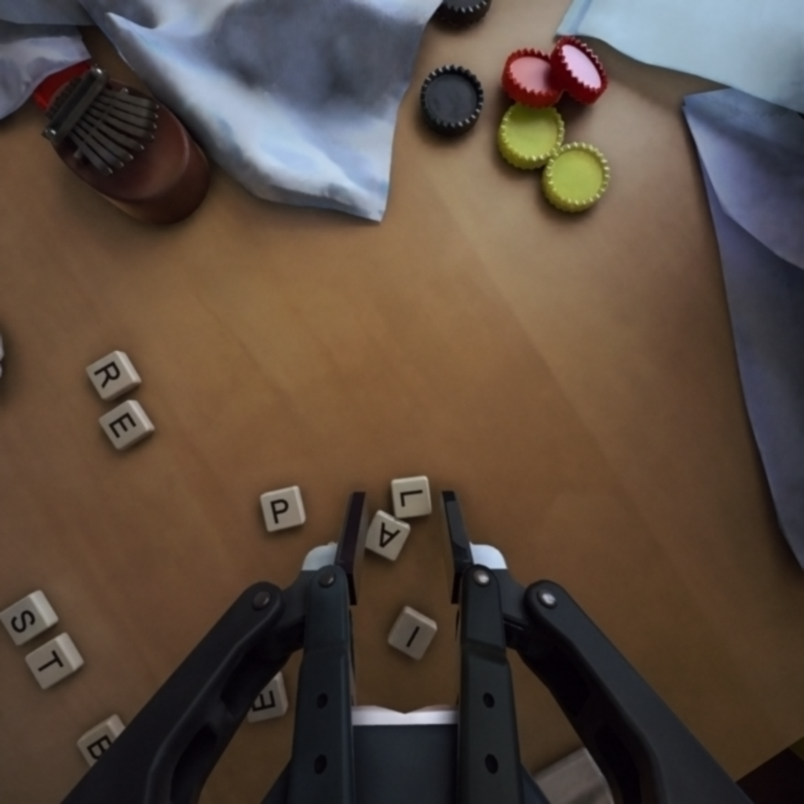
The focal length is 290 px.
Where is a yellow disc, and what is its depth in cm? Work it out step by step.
Pixel: (532, 138)
Edge pixels: (497, 133), (562, 140)
Size in the image = sqrt((562 - 497)^2 + (140 - 133)^2) = 65 px
Actual size ≈ 3.3 cm
Distance = focal length * actual size / size in the image = 290 * 3.3 / 65 = 14.7 cm
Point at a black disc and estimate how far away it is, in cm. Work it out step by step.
Pixel: (455, 115)
Edge pixels: (420, 99), (482, 102)
Size in the image = sqrt((482 - 420)^2 + (102 - 99)^2) = 62 px
Actual size ≈ 3.2 cm
Distance = focal length * actual size / size in the image = 290 * 3.2 / 62 = 15.0 cm
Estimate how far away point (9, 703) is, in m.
0.14
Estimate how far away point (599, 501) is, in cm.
14.8
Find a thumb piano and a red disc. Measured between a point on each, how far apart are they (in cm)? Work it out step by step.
Thumb piano: pixel (164, 179), depth ≈ 13.1 cm
Red disc: pixel (580, 71), depth ≈ 14.0 cm
Difference in the image plane ≈ 20.6 cm
Depth difference = 14.0 - 13.1 = 0.9 cm
Total distance = sqrt(difference in the image plane^2 + depth difference^2) = sqrt(20.6^2 + 0.9^2) = 20.6 cm
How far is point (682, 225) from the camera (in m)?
0.15
